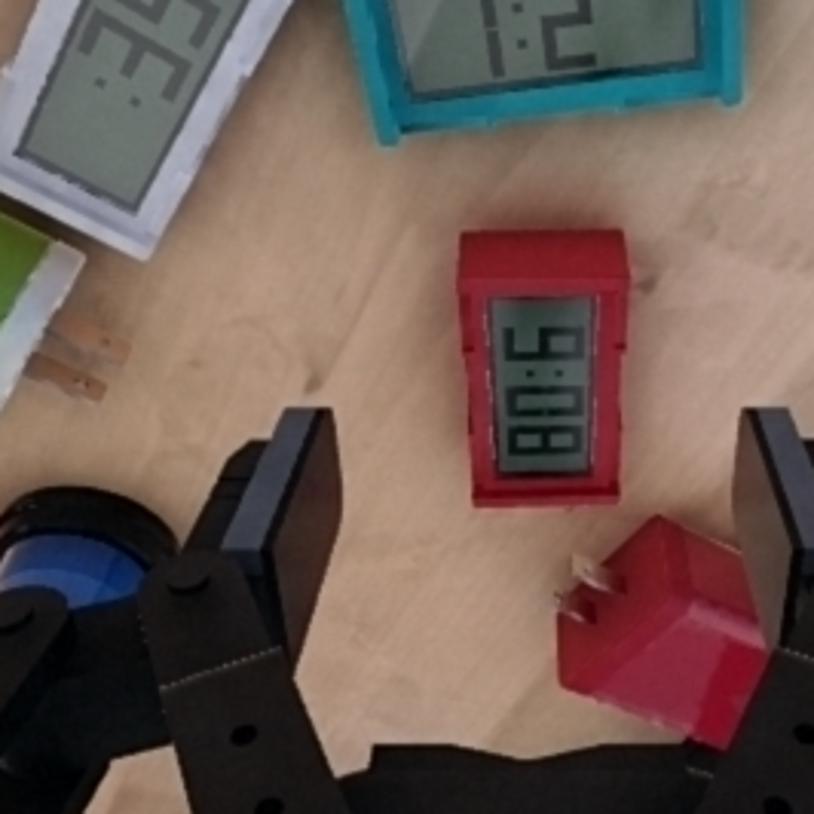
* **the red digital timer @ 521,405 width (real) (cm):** 3
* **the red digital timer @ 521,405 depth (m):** 0.22
